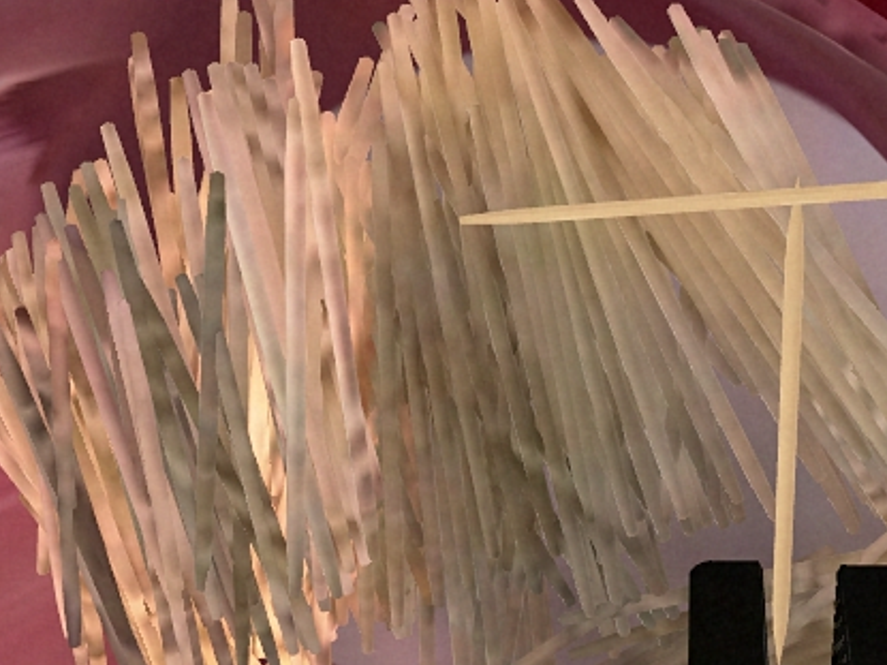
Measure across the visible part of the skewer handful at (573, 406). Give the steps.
Actual size ≈ 1.2 cm
Endpoints: (514, 425), (613, 395)
Size in pixels = √((613 − 514)² + (425 − 395)²) = 103 px
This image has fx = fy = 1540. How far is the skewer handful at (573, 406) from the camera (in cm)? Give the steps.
Depth = focal length × actual size / size in pixels = 1540 × 1.2 / 103 = 17.9 cm
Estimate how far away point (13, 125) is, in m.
0.16
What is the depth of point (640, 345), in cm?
17.0
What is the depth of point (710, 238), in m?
0.16
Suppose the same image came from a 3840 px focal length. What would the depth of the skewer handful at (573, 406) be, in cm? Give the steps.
Depth = focal length × actual size / size in pixels = 3840 × 1.2 / 103 = 44.7 cm
